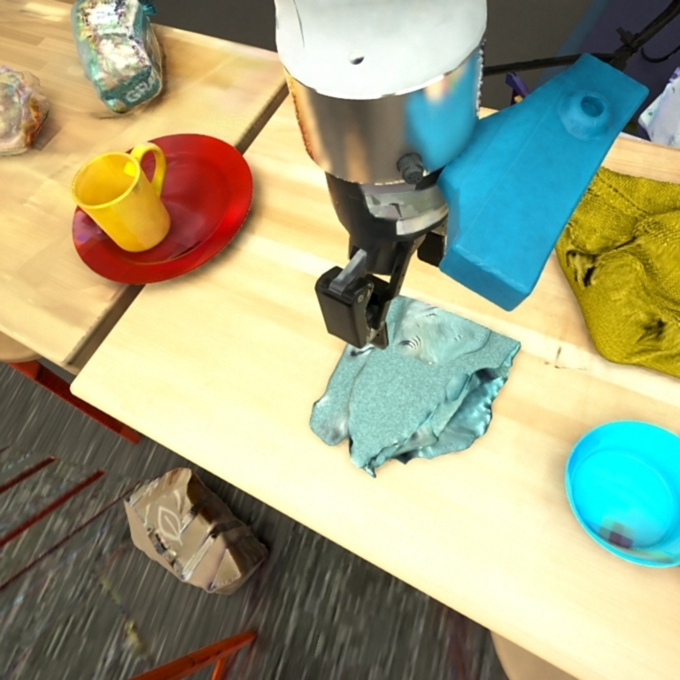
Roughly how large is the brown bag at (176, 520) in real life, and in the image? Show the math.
Physical size ≈ 39.0 cm
Opposite edges: (139, 482), (239, 586)
Apparent size = √((239 - 139)² + (586 - 482)²) = 144 px
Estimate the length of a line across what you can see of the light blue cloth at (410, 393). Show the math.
Physical size ≈ 17.4 cm
Opposite edges: (337, 362), (488, 427)
Apparent size = √((488 - 337)² + (427 - 362)²) = 164 px
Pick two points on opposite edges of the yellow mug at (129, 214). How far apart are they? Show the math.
Physical size ≈ 12.7 cm
Opposite edges: (111, 152), (140, 251)
Apparent size = √((140 - 111)² + (251 - 152)²) = 103 px
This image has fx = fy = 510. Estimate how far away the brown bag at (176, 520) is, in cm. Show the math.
Depth = focal length × physical size / apparent size = 510 × 39.0 / 144 = 138.1 cm
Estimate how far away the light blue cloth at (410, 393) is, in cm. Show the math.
Depth = focal length × physical size / apparent size = 510 × 17.4 / 164 = 54.1 cm
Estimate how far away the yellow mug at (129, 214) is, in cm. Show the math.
Depth = focal length × physical size / apparent size = 510 × 12.7 / 103 = 62.9 cm
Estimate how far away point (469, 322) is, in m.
0.558
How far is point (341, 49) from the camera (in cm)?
18.6
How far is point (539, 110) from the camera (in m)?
0.236
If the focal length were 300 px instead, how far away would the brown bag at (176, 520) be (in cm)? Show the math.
Depth = focal length × physical size / apparent size = 300 × 39.0 / 144 = 81.2 cm
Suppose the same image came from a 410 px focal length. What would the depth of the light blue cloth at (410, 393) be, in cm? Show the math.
Depth = focal length × physical size / apparent size = 410 × 17.4 / 164 = 43.5 cm
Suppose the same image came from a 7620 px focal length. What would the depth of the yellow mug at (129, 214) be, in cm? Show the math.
Depth = focal length × physical size / apparent size = 7620 × 12.7 / 103 = 939.6 cm
